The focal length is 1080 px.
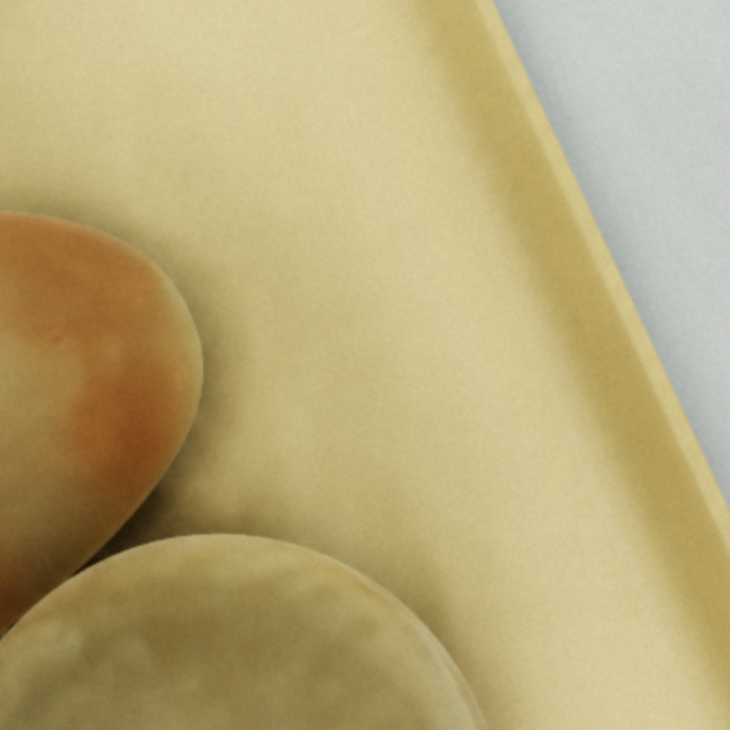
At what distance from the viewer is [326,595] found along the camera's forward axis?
10.9cm

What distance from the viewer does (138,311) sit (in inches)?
5.17

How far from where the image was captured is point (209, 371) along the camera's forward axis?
0.151 m

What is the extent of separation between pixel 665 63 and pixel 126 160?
0.084 metres

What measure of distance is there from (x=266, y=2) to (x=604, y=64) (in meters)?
0.053

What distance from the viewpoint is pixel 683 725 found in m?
0.142

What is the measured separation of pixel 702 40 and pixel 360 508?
9.2 cm

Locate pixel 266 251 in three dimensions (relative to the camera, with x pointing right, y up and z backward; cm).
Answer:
(-1.4, 1.6, -15.6)

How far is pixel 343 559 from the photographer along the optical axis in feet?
0.474

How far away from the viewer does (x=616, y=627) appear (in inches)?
5.69

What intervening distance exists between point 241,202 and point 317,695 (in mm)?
79

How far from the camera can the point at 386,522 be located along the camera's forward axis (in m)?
0.146

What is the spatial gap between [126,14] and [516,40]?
0.198ft

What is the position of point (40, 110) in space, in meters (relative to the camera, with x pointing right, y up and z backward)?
(-0.048, 0.038, -0.160)

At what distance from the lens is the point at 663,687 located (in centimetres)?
14.3

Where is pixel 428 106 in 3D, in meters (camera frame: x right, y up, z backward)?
(0.009, 0.039, -0.164)

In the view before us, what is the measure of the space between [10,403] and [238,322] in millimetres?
40

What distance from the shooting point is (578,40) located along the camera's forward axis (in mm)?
172
